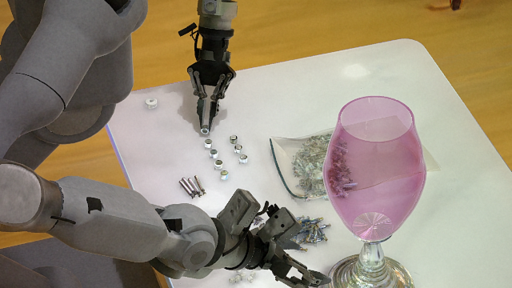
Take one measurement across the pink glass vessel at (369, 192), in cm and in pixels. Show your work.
Physical size ≈ 15.2 cm
Edges: (326, 192), (422, 192)
Size in pixels = 422 − 326 = 96 px
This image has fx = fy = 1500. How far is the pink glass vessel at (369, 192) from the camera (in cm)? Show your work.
Distance from the camera = focal length × physical size / size in pixels = 1500 × 15.2 / 96 = 237.5 cm
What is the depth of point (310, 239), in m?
2.68
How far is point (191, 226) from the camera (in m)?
2.14
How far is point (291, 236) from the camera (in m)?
2.28
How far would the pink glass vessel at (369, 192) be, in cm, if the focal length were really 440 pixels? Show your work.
Distance from the camera = focal length × physical size / size in pixels = 440 × 15.2 / 96 = 69.7 cm
